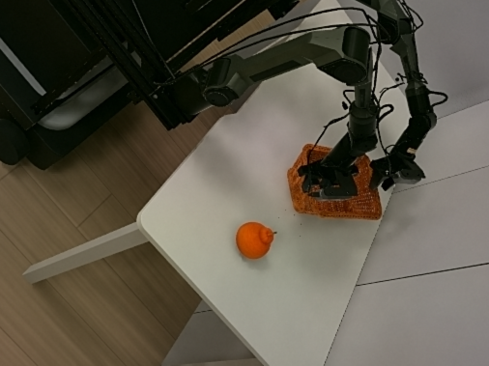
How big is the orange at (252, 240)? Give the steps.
True size ≈ 8.4 cm
Edge pixels: (236, 232), (269, 248)
Size in the image = √((269 - 236)² + (248 - 232)²) = 37 px
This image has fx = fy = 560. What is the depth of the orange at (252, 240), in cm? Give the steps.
Depth = focal length · true size / size in the image = 560 · 8.4 / 37 = 127.1 cm
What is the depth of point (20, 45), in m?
1.611
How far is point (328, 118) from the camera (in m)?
1.734
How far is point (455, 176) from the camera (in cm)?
168.4
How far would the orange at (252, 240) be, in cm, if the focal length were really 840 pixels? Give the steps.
Depth = focal length · true size / size in the image = 840 · 8.4 / 37 = 190.7 cm
